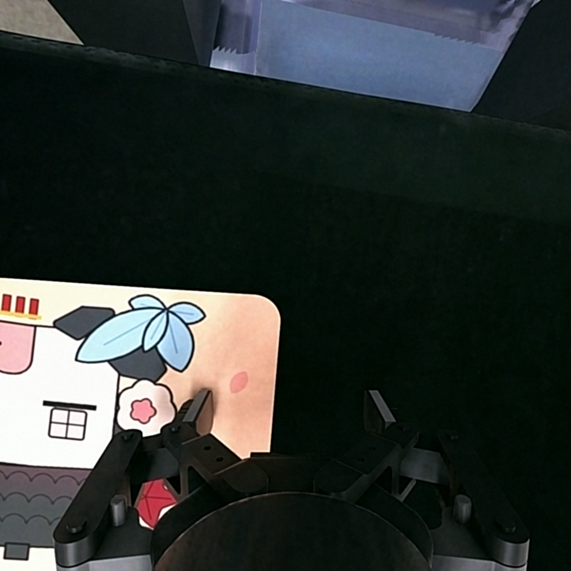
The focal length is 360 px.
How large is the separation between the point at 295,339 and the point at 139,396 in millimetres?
93

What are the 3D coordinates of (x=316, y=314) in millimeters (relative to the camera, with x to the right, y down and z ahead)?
(18, 17, 208)

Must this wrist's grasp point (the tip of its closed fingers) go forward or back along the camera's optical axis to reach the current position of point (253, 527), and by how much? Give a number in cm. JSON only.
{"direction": "back", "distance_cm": 13.6}

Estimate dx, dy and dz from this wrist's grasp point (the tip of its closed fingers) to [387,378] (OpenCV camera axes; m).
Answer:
(0.060, -0.011, 0.010)

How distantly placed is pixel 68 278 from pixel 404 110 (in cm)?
20.3

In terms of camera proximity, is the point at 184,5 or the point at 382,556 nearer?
the point at 382,556

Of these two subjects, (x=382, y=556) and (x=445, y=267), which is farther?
(x=445, y=267)

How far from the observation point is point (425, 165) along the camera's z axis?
0.204 meters

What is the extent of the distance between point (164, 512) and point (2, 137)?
220 mm

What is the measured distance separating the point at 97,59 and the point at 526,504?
37.1cm

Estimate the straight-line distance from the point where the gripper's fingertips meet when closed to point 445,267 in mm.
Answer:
122

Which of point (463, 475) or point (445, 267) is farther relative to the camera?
point (445, 267)

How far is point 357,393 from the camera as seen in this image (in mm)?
218

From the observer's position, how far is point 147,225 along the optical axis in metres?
0.191

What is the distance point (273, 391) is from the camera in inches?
8.23

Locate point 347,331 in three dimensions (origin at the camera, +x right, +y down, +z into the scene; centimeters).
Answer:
(3.6, 2.7, 21.2)

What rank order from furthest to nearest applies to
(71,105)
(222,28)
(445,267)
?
(222,28) → (445,267) → (71,105)

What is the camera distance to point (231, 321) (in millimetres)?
201

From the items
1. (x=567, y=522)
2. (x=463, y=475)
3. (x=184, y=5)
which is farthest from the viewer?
(x=184, y=5)

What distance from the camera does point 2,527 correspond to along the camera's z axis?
0.201m

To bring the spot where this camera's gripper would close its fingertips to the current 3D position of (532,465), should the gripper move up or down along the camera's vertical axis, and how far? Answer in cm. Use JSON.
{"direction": "down", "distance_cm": 5.3}

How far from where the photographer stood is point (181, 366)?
0.659ft

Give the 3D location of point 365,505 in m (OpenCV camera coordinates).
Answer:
(0.025, 0.070, 0.114)

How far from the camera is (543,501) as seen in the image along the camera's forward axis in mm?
245

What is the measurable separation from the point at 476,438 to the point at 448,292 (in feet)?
0.325

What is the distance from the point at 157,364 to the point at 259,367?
0.186 ft

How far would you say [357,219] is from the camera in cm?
20.4
